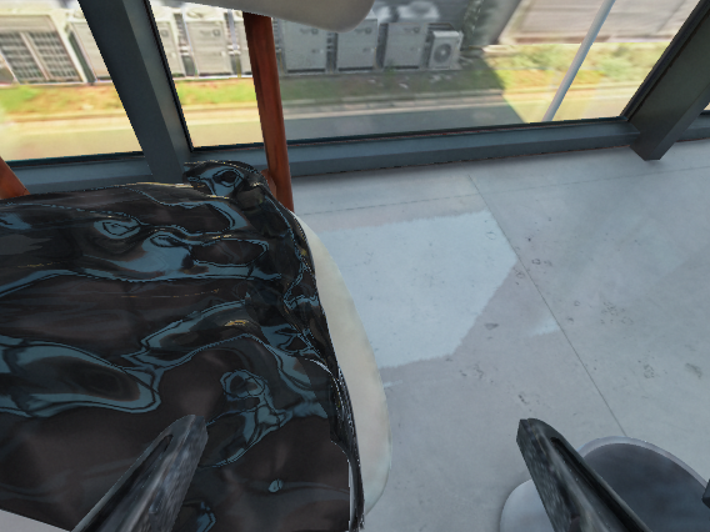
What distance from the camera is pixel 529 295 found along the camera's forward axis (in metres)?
0.924

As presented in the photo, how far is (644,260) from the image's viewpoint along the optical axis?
1.021 m

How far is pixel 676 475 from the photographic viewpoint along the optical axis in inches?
19.85

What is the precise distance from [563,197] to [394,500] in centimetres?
94.4

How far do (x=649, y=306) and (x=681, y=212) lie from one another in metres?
0.426

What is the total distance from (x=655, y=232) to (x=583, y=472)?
127.9cm

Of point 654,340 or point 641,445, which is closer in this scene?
point 641,445

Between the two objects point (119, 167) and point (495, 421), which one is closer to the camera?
point (495, 421)

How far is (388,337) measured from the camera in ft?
2.721

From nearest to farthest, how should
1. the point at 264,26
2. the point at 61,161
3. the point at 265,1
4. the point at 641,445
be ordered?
the point at 265,1, the point at 264,26, the point at 641,445, the point at 61,161

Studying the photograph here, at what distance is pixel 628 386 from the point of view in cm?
80.9

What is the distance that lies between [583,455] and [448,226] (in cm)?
64.3

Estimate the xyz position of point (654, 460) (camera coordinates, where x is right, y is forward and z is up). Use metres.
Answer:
(0.398, 0.514, -0.257)

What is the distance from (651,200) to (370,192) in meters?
0.866

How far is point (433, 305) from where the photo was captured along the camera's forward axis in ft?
2.906

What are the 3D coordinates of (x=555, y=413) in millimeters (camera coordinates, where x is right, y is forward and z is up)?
(395, 763, -290)

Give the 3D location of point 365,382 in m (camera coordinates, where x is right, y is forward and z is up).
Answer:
(0.009, 0.328, -0.098)

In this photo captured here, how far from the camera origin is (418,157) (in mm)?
1140

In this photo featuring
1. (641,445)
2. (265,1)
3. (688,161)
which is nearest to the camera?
(265,1)

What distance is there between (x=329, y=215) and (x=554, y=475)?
3.118ft

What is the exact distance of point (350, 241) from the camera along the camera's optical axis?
0.975 metres

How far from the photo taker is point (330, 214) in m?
1.024
